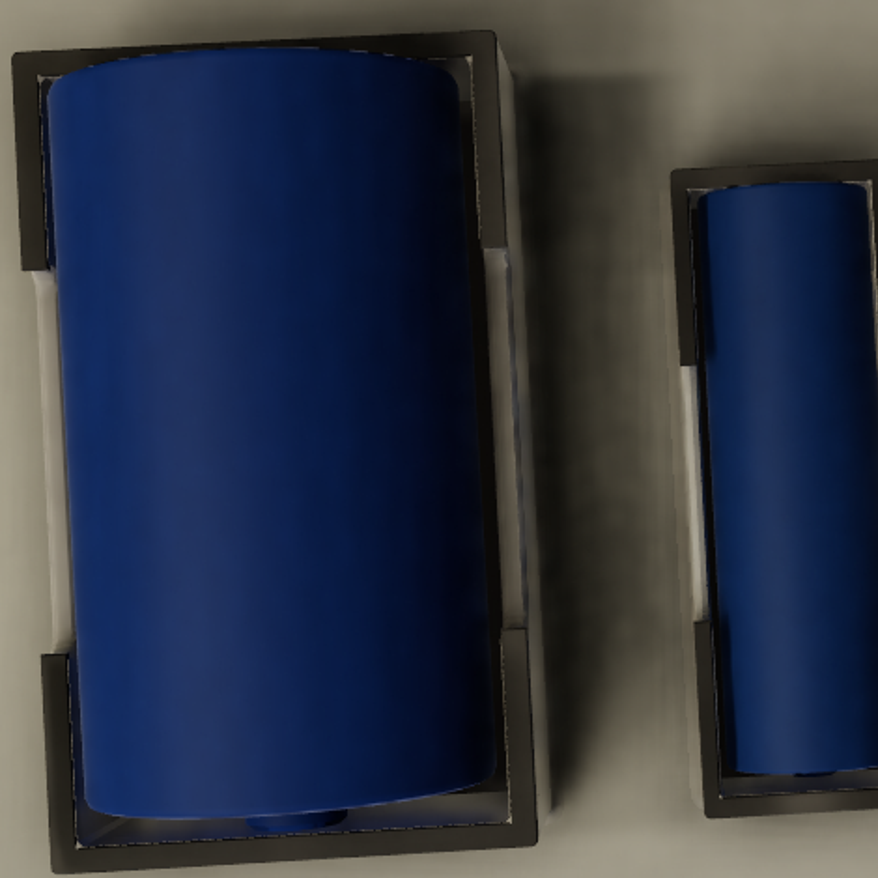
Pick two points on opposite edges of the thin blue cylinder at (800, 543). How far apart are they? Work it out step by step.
Actual span ~ 4.9 cm
Edge pixels: (781, 181), (813, 776)
Apparent span = sqrt((813 - 781)**2 + (776 - 181)**2) = 596 px
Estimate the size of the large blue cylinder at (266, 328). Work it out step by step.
Actual span ~ 5.9 cm
Edge pixels: (251, 46), (293, 831)
Apparent span = sqrt((293 - 251)**2 + (831 - 46)**2) = 786 px
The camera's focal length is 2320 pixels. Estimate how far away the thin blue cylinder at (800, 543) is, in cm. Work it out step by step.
Distance from the camera = focal length * actual span / apparent span = 2320 * 4.9 / 596 = 19.1 cm
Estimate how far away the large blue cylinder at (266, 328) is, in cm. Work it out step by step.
Distance from the camera = focal length * actual span / apparent span = 2320 * 5.9 / 786 = 17.4 cm
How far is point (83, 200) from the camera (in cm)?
17.8
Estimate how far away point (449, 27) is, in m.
0.207
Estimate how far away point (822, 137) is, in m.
0.208
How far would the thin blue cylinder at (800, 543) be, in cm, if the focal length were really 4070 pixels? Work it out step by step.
Distance from the camera = focal length * actual span / apparent span = 4070 * 4.9 / 596 = 33.5 cm
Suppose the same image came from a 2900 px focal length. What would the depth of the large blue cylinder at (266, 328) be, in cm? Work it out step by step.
Distance from the camera = focal length * actual span / apparent span = 2900 * 5.9 / 786 = 21.8 cm
